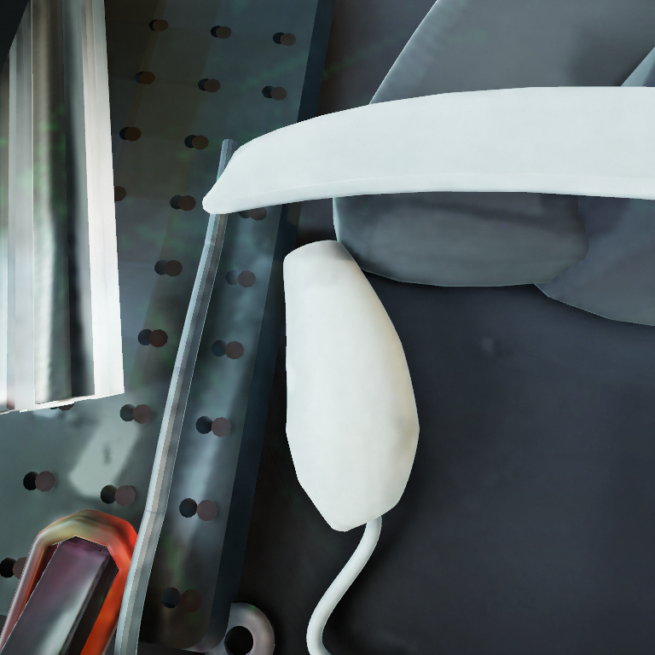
Input: whether point (537, 455) is farther from the viewer than point (568, 251)
Format: JSON
Output: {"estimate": true}
Input: whether point (269, 321) is farther from the viewer than point (365, 397)
Format: JSON
Output: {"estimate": true}
Input: whether the washer seen at (257, 628) is farther from the viewer than point (302, 240)
Format: JSON
Output: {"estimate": false}
